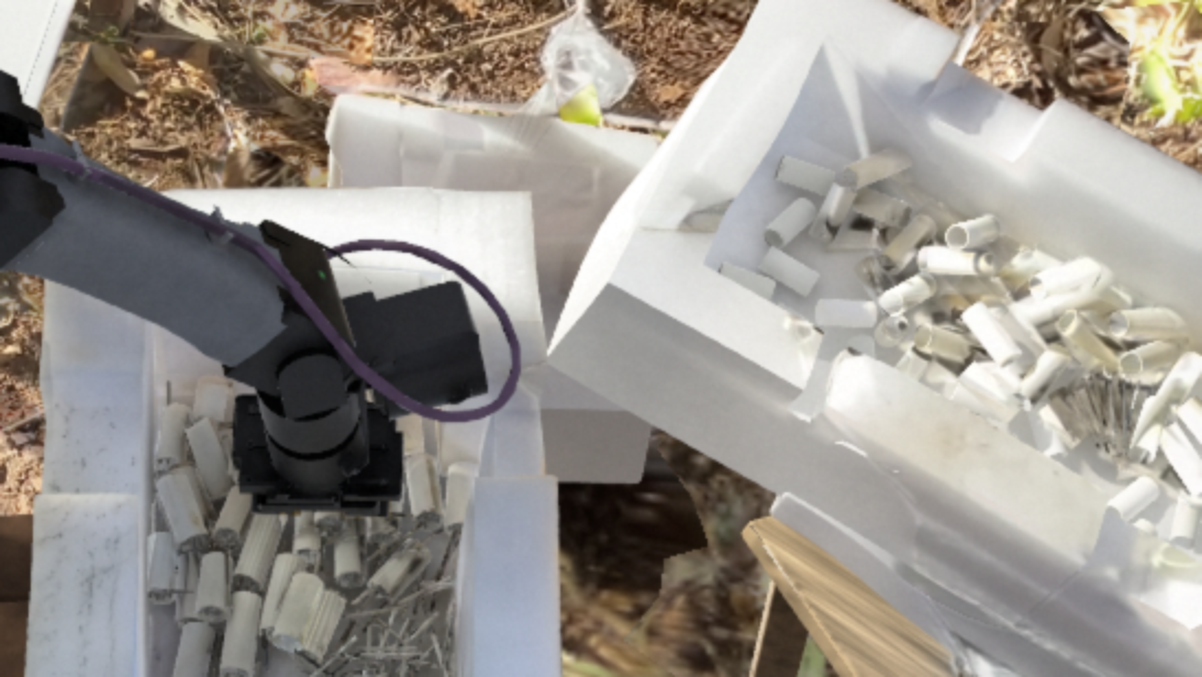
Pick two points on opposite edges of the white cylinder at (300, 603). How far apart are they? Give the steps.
Actual span ≈ 5.0 cm
Endpoints: (284, 650), (311, 574)
Apparent span = √((311 − 284)² + (650 − 574)²) = 81 px
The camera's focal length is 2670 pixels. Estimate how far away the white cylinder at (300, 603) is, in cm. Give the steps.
Depth = focal length × actual span / apparent span = 2670 × 5.0 / 81 = 164.8 cm
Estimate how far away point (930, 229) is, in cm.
209.6
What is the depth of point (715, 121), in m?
1.998
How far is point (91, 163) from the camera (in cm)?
131.7
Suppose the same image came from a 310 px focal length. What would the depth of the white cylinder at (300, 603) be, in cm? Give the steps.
Depth = focal length × actual span / apparent span = 310 × 5.0 / 81 = 19.1 cm
